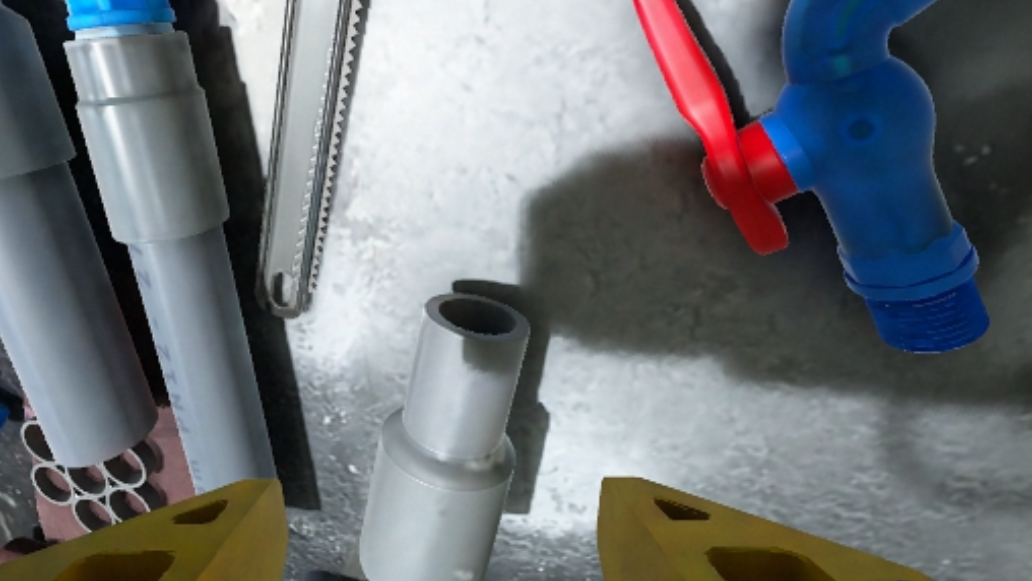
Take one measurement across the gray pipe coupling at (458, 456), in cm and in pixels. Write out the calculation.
True size ≈ 4.0 cm
Opposite edges: (380, 436), (513, 470)
Size in the image = √((513 − 380)² + (470 − 436)²) = 137 px
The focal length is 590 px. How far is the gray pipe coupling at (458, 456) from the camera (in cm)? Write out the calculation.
Depth = focal length × true size / size in the image = 590 × 4.0 / 137 = 17.2 cm
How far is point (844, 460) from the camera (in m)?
0.171
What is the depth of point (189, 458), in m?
0.190
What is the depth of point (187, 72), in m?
0.160
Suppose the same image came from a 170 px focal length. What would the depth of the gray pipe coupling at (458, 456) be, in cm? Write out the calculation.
Depth = focal length × true size / size in the image = 170 × 4.0 / 137 = 5.0 cm
